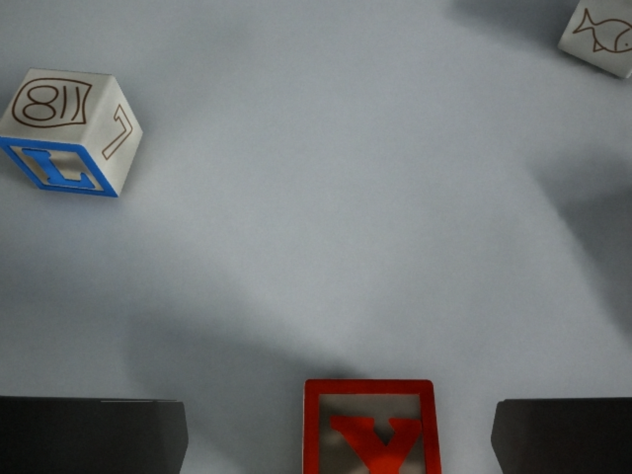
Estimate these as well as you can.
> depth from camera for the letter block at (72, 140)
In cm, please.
About 15.0 centimetres.
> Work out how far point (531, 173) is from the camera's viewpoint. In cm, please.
About 17.8 centimetres.
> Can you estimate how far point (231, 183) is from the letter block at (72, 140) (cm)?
About 5.3 centimetres.
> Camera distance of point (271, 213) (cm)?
About 17.2 centimetres.
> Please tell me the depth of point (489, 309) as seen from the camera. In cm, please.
About 15.5 centimetres.
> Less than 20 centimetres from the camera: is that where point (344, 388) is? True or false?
True.
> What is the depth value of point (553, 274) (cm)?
About 16.0 centimetres.
